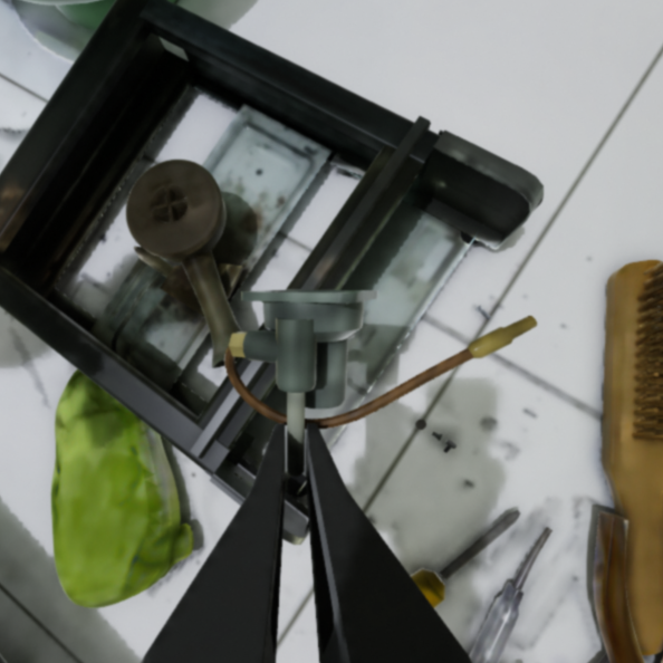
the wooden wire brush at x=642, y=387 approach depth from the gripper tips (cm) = 8.5
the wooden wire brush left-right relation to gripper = right
